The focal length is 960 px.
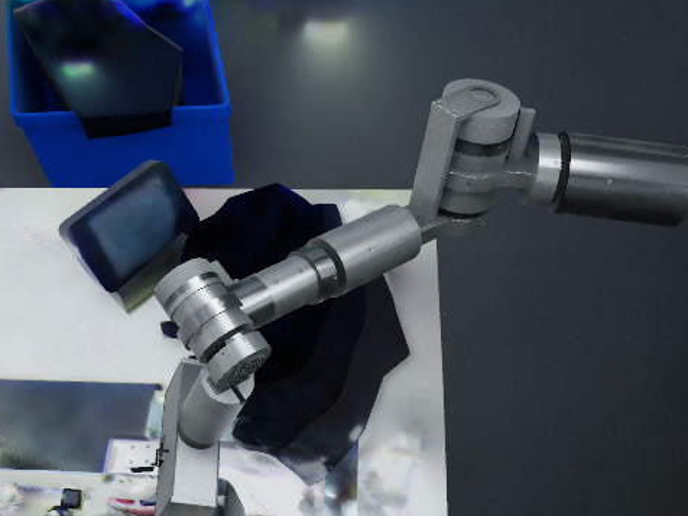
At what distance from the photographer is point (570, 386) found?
2.60m

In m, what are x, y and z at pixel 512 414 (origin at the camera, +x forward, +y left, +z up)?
(2.557, -0.442, -0.411)

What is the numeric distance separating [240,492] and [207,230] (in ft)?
1.43

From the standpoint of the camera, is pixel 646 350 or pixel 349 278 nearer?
pixel 349 278

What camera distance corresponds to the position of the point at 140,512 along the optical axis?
41.84 inches

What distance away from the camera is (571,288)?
2.78 m

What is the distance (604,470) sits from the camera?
2.46 m

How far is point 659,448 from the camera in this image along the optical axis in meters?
2.50

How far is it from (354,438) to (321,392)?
0.280 feet

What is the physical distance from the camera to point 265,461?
143.4cm

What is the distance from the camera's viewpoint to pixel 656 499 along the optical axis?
2.42m

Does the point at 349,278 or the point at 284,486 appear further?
the point at 284,486

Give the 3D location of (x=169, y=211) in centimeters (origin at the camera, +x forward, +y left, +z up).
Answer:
(160.9, 29.6, 7.9)

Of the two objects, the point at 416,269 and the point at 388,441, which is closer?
the point at 388,441

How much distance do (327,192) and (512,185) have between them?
0.80 metres

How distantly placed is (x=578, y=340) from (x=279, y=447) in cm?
146.3

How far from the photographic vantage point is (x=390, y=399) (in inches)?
58.90
